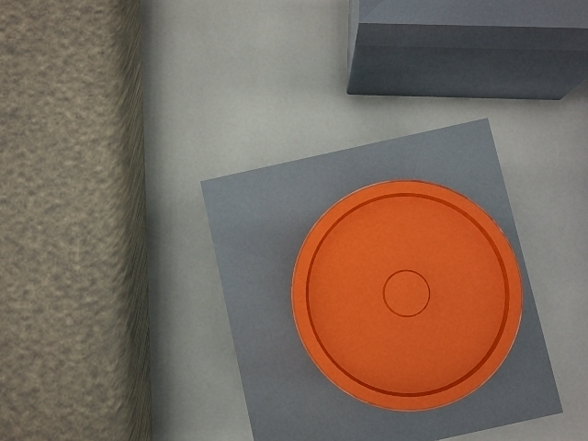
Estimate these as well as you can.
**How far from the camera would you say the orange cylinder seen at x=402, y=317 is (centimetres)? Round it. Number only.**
15

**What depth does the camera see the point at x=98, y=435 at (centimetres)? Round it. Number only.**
24

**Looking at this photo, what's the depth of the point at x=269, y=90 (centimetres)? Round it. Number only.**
30

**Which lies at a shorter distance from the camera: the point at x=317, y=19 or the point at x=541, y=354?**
point at x=541, y=354

